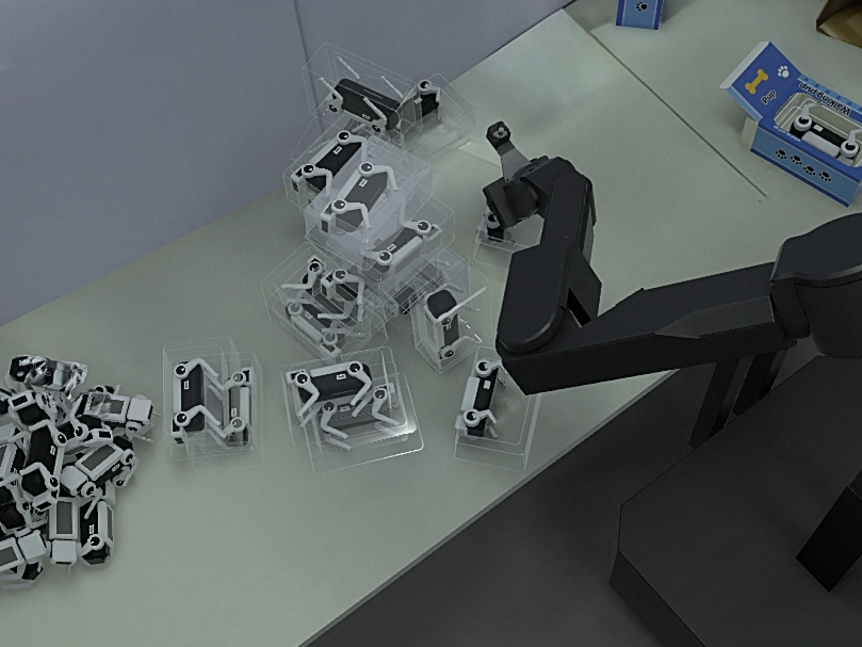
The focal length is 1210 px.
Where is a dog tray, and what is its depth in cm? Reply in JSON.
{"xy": [368, 392], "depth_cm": 169.2}
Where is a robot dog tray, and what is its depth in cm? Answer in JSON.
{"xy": [421, 149], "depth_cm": 193.3}
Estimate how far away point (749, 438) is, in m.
2.234
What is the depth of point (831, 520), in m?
1.930
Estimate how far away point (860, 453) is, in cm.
219.7
